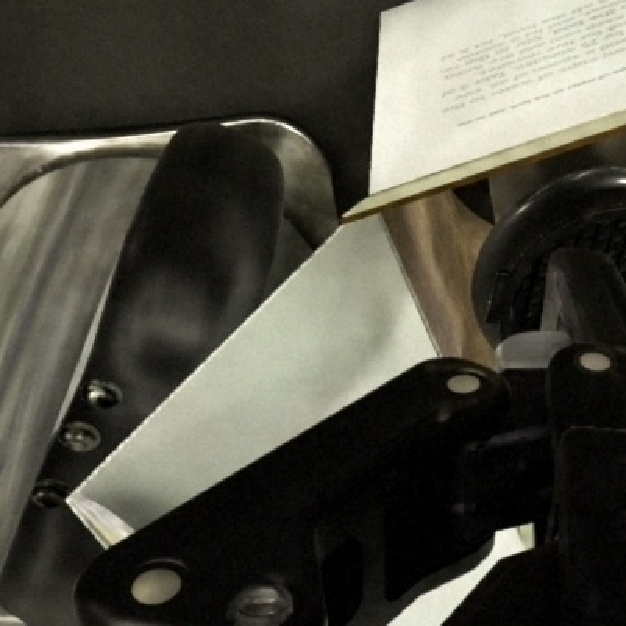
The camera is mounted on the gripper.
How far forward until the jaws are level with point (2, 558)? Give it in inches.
1.8 in.
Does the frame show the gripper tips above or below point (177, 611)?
Above.
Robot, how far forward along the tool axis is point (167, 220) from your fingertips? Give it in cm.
7.8 cm.
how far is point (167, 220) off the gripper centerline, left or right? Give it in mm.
Left 88 mm.
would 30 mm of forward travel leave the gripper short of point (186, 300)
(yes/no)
Yes.
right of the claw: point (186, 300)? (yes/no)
No.
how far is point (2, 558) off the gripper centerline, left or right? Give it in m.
Left 0.136 m.
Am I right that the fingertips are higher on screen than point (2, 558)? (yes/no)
Yes.
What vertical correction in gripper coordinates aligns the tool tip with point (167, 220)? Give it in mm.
Down 14 mm.
